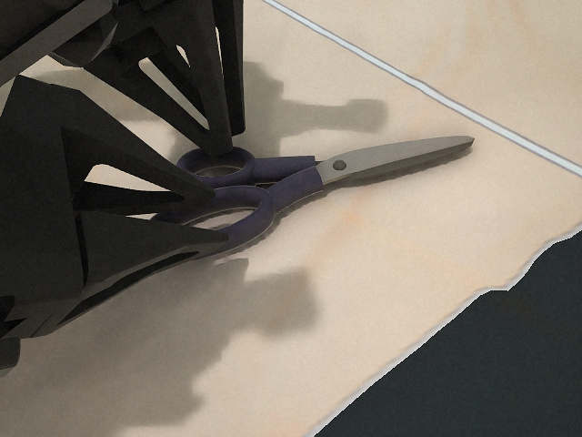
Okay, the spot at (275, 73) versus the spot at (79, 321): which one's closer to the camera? spot at (79, 321)
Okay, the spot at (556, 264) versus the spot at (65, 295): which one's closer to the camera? spot at (65, 295)
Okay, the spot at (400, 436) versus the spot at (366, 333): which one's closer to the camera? spot at (400, 436)
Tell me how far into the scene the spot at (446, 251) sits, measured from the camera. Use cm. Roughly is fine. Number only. 19
